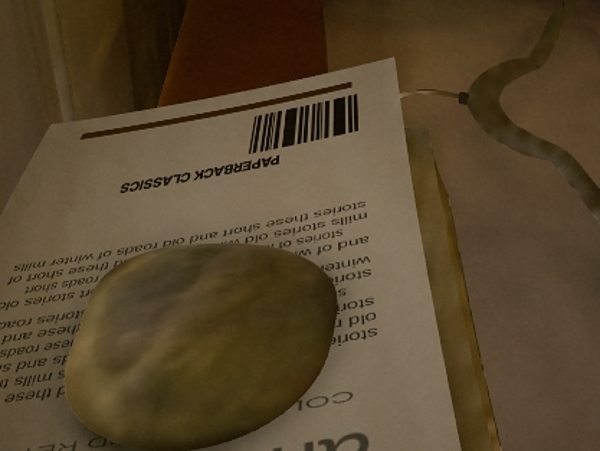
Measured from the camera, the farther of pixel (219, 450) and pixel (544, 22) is pixel (544, 22).
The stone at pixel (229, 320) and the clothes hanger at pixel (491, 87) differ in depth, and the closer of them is the stone.
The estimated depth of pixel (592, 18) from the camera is 718 mm.
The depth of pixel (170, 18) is 870 mm.
